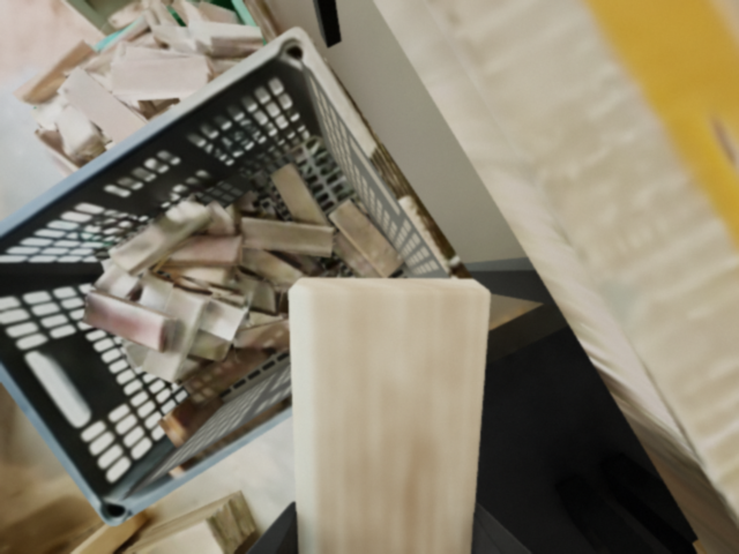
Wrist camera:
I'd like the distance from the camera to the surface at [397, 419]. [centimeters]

Close to 9 centimeters.

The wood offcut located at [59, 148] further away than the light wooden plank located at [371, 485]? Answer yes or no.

Yes

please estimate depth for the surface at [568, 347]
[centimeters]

The camera is 70 centimeters from the surface at [568, 347].

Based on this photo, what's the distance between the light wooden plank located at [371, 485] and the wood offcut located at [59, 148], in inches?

~27 inches

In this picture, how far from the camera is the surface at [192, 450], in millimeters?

Close to 449 millimeters.

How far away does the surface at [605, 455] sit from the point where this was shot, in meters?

Roughly 0.70 meters.

